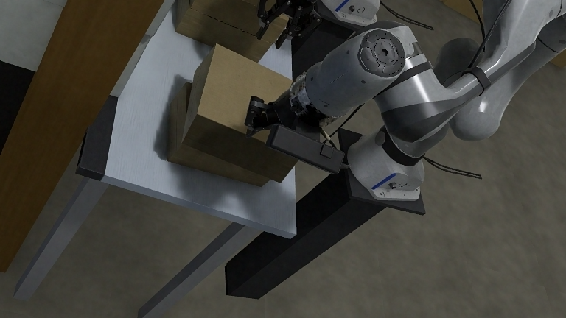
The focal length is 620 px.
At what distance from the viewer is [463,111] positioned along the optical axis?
4.034 ft

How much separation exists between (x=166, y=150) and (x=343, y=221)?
592 millimetres

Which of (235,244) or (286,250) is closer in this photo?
(235,244)

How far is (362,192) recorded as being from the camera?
4.855 feet

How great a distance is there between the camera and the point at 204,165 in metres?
1.253

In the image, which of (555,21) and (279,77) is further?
(279,77)

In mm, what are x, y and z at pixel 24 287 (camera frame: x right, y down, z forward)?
(-672, 334, 1615)

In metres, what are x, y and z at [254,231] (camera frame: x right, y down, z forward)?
(-0.064, 0.163, 1.391)

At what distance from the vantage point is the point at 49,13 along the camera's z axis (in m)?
1.068

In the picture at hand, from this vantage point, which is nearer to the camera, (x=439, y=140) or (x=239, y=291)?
(x=439, y=140)

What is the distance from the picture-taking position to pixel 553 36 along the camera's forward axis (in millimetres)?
1134

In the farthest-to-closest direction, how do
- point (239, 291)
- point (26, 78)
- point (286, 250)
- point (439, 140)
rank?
point (239, 291)
point (286, 250)
point (439, 140)
point (26, 78)

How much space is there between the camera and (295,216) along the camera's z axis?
4.420 feet

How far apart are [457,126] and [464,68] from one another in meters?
0.131

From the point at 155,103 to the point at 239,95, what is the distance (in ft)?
0.720

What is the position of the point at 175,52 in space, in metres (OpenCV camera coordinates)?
(-0.245, -0.242, 1.409)

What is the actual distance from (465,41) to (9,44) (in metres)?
0.912

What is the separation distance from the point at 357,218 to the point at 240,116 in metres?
0.616

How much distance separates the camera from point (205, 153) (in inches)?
47.79

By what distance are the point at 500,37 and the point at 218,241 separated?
82.2cm

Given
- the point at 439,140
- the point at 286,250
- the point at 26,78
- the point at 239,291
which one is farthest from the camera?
the point at 239,291

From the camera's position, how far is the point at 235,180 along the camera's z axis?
1307 millimetres

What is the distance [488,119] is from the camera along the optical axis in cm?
122.0
